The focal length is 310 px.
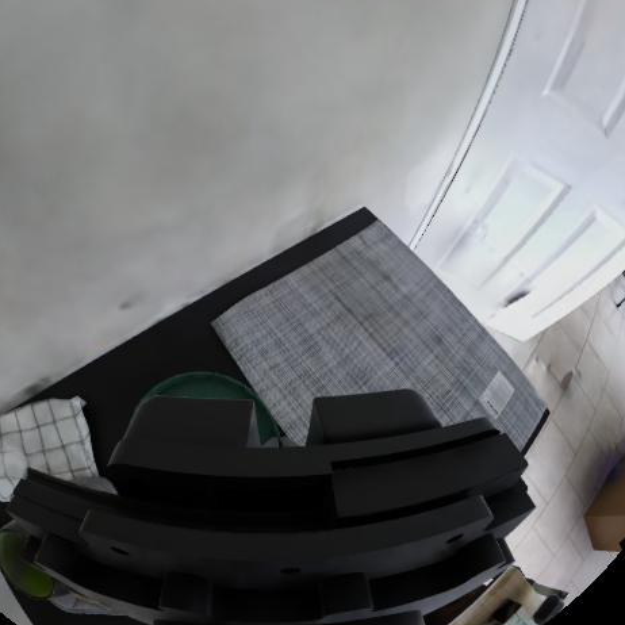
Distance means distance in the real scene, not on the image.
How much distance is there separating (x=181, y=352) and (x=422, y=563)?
0.398 meters

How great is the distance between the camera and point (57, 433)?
0.285m

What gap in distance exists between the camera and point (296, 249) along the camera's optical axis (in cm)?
46.9

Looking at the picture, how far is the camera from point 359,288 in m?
0.448

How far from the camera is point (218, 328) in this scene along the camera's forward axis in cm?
39.7

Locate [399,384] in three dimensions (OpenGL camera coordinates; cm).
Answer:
(11.7, -9.9, -39.4)

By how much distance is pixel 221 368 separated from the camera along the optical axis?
380 mm

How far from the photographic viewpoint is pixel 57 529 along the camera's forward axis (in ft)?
0.079

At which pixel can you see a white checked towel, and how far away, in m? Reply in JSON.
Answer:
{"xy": [62, 434], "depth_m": 0.287}

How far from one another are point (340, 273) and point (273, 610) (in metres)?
0.442

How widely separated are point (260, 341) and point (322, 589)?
37.5 cm

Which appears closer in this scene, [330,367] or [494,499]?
[494,499]

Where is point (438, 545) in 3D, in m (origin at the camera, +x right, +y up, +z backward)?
(0.016, -0.030, -0.029)

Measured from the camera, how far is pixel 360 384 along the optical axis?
38.9cm

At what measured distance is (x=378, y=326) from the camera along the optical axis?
0.426 meters

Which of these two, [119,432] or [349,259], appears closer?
[119,432]

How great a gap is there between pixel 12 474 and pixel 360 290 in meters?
0.582
